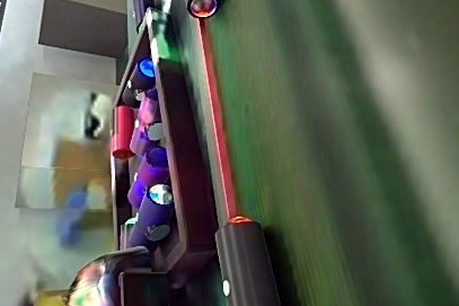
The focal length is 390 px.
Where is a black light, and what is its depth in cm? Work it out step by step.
Pixel: (243, 236)
Endpoints: (225, 295), (276, 286)
Span in the image = √((276 - 225)² + (295 - 286)²) = 52 px
True span ≈ 4.2 cm
Distance = focal length · true span / span in the image = 390 · 4.2 / 52 = 31.5 cm
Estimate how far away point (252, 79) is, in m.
0.416
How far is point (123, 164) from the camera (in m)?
0.781
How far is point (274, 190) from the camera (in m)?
0.356
